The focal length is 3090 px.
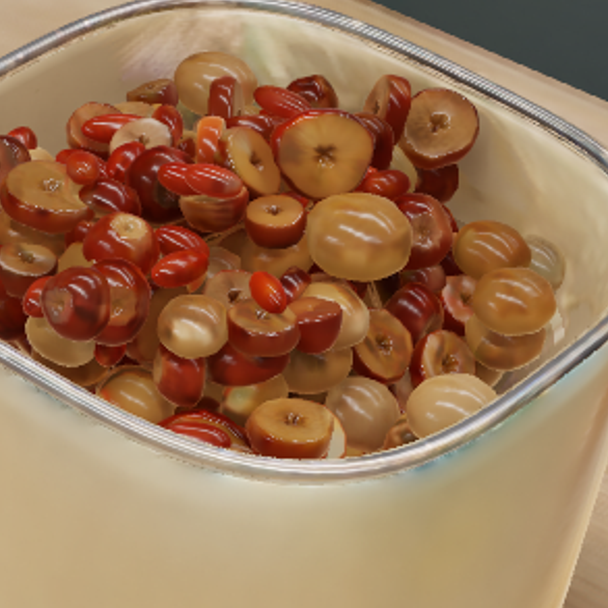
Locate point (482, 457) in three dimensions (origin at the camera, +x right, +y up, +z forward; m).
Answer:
(0.033, -0.028, 0.565)

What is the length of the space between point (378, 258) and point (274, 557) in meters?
0.07

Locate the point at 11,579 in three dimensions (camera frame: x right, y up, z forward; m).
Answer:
(-0.056, -0.053, 0.589)

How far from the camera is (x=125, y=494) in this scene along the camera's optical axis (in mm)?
558

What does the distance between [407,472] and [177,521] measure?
4.2 cm

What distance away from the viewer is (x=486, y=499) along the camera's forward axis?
57.5 centimetres

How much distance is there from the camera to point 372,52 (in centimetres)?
66.4

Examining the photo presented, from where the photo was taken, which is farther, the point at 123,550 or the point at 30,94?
the point at 30,94

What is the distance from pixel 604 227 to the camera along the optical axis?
2.067 feet

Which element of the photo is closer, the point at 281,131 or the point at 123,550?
the point at 123,550

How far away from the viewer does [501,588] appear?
59.9 centimetres

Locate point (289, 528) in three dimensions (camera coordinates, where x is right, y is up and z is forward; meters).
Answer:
(-0.003, -0.040, 0.551)

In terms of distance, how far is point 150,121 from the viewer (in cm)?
62.8

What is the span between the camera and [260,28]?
67.0 centimetres

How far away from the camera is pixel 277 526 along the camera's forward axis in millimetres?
551

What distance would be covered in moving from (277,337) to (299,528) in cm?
4.5

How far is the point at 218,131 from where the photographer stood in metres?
0.61

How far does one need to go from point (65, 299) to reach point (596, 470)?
11.5 cm

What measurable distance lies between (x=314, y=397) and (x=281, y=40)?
0.330 ft

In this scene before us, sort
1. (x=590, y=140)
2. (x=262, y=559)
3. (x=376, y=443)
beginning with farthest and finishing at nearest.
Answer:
(x=590, y=140), (x=376, y=443), (x=262, y=559)

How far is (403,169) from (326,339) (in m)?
0.07

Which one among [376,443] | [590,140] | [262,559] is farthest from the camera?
[590,140]

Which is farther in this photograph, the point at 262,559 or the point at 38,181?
the point at 38,181
